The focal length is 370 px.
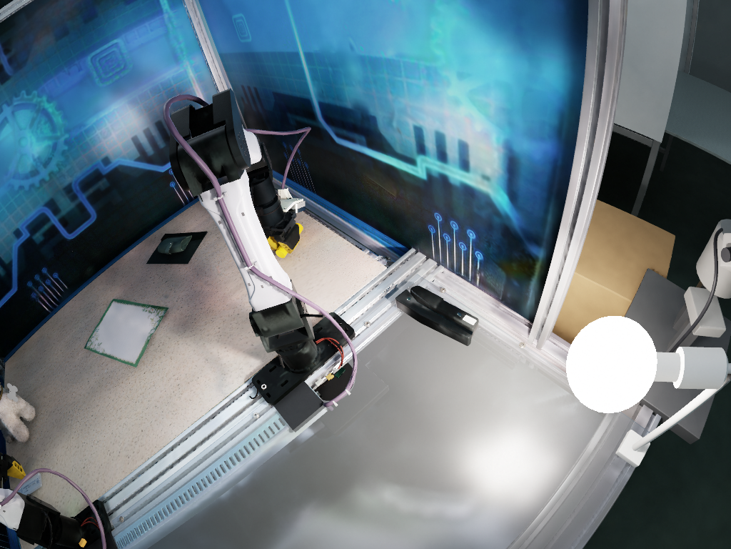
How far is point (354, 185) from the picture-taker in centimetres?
80.1

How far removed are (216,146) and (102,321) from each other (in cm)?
74.0

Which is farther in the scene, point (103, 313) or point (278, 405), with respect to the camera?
point (103, 313)

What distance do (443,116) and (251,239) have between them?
1.029 feet

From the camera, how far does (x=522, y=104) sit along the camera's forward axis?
0.363 m

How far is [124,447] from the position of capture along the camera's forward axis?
560 millimetres

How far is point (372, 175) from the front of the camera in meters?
0.718

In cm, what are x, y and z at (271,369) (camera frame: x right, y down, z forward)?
(-16.8, 16.9, 62.4)

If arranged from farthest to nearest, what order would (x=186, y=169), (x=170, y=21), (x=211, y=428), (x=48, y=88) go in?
(x=170, y=21)
(x=48, y=88)
(x=211, y=428)
(x=186, y=169)

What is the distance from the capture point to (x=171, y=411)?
1.983 ft

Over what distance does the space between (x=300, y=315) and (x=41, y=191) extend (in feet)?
3.021

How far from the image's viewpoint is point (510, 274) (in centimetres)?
57.2

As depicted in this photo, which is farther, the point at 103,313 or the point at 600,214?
the point at 103,313

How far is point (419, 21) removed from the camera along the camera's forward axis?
0.385 meters

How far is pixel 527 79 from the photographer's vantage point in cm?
33.6

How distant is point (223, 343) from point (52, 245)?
28.98 inches

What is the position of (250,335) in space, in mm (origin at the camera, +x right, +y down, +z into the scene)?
(-230, 122, 697)
